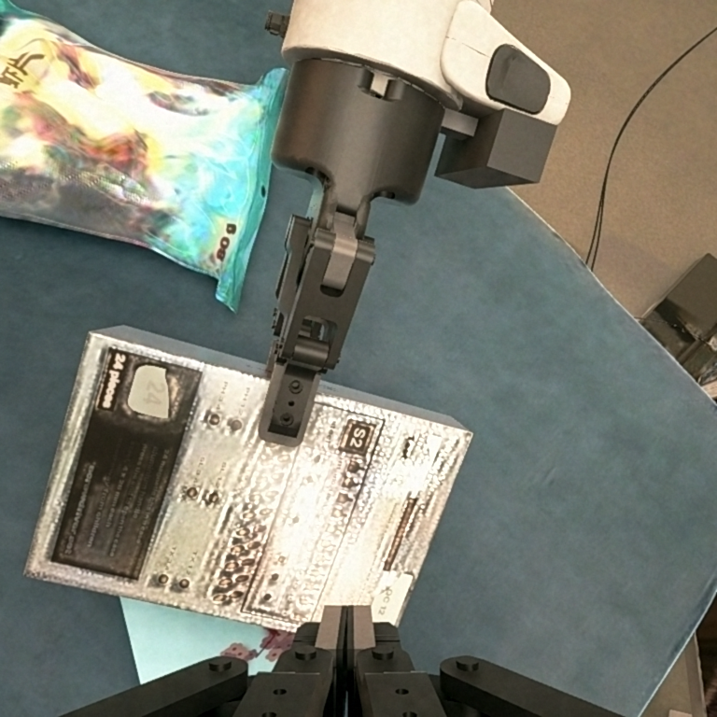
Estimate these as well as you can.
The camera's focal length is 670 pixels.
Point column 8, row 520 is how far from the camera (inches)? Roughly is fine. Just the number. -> 14
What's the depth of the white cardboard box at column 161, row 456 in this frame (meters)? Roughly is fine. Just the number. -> 0.32
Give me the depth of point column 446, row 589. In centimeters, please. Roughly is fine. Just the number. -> 41
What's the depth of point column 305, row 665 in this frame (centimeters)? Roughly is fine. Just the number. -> 15
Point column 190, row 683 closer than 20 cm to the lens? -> yep
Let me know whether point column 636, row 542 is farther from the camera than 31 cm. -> yep
